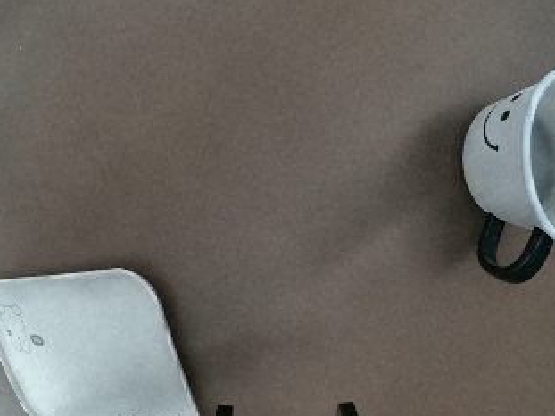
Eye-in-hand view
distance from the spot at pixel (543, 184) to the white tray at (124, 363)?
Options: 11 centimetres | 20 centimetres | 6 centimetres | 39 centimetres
39 centimetres
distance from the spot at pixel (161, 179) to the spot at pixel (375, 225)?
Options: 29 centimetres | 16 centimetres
16 centimetres
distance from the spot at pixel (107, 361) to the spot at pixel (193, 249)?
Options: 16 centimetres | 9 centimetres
16 centimetres
